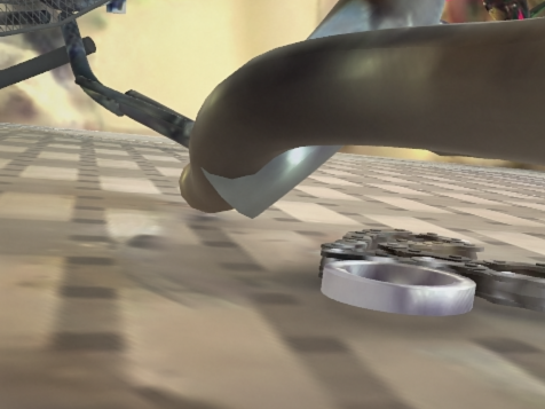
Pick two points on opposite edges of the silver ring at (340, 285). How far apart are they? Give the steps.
Physical size ≈ 3.7 cm
Edge pixels: (321, 279), (474, 297)
Apparent size = √((474 − 321)² + (297 − 279)²) = 154 px
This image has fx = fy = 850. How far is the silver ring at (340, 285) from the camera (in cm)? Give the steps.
Distance from the camera = focal length × physical size ÷ apparent size = 850 × 3.7 ÷ 154 = 20.4 cm
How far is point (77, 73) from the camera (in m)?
1.126
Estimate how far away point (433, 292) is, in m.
0.194
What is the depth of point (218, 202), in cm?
28.9
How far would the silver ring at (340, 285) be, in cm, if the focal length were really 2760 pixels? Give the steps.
Distance from the camera = focal length × physical size ÷ apparent size = 2760 × 3.7 ÷ 154 = 66.3 cm
